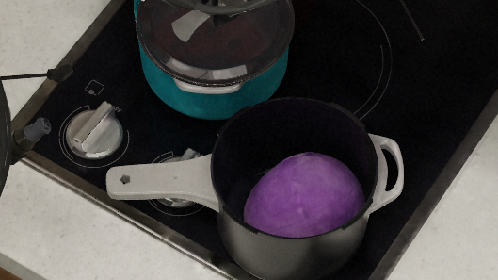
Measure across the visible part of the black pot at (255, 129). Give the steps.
Real size ≈ 11.4 cm
Edge pixels: (222, 241), (300, 97)
Size in the image = √((300 - 222)² + (241 - 97)²) = 164 px
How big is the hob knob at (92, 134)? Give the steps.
Real size ≈ 4.2 cm
Edge pixels: (69, 147), (119, 121)
Size in the image = √((119 - 69)² + (147 - 121)²) = 56 px
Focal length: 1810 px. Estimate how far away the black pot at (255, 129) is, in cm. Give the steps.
Depth = focal length · real size / size in the image = 1810 · 11.4 / 164 = 125.8 cm
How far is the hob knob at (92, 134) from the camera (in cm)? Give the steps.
Depth = focal length · real size / size in the image = 1810 · 4.2 / 56 = 135.8 cm
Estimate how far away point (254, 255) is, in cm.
124.7
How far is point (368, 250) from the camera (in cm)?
129.7
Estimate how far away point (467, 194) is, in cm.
132.4
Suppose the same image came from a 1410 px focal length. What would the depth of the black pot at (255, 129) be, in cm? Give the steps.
Depth = focal length · real size / size in the image = 1410 · 11.4 / 164 = 98.0 cm
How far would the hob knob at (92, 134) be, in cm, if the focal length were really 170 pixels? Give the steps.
Depth = focal length · real size / size in the image = 170 · 4.2 / 56 = 12.8 cm
